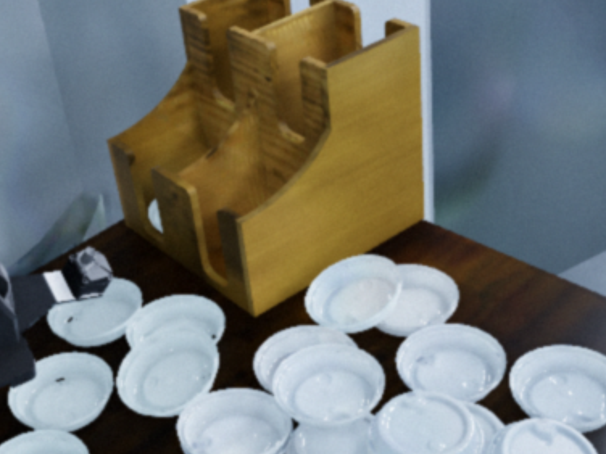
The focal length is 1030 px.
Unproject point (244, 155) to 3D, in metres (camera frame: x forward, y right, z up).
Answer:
(1.026, -0.059, 0.071)

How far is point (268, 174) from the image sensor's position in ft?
3.457

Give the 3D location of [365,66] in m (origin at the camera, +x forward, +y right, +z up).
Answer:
(0.930, 0.055, 0.144)

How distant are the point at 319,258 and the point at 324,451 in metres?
0.241

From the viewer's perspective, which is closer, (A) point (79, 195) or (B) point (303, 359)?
(B) point (303, 359)

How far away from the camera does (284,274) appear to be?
3.179 ft

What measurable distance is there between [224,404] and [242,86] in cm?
33.1

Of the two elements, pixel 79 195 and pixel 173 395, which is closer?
pixel 173 395

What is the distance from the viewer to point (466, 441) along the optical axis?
2.515 ft

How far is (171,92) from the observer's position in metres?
1.079

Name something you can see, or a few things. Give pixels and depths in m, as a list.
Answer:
- brown wooden holder [239,176]: 1.033 m
- cup lid [181,351]: 0.897 m
- white lid [300,388]: 0.850 m

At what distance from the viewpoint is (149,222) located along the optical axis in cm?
108.1

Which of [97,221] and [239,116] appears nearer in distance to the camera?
[239,116]

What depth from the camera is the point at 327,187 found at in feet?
3.153

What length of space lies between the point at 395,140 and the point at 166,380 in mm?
321

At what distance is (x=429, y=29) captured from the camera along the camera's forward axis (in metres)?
2.068

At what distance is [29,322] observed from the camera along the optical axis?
692 millimetres

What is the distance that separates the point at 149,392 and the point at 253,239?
164 mm
